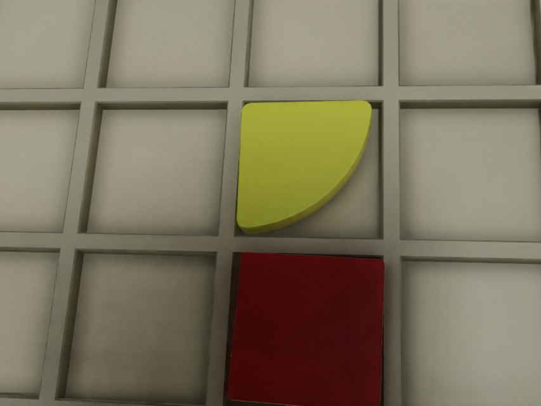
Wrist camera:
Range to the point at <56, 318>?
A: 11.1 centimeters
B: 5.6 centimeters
A
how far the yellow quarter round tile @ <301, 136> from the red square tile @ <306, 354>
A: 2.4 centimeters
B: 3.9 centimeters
B
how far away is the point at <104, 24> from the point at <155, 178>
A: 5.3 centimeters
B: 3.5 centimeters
B
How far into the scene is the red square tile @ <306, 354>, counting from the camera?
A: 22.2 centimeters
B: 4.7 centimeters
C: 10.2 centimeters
C
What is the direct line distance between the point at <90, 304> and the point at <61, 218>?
1.8 centimeters
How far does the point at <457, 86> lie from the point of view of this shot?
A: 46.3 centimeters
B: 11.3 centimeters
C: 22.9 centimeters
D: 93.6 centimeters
B
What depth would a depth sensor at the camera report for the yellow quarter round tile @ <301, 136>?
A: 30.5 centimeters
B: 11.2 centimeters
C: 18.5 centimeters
B
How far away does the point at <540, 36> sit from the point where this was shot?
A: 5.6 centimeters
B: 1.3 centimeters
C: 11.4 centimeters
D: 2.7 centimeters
C
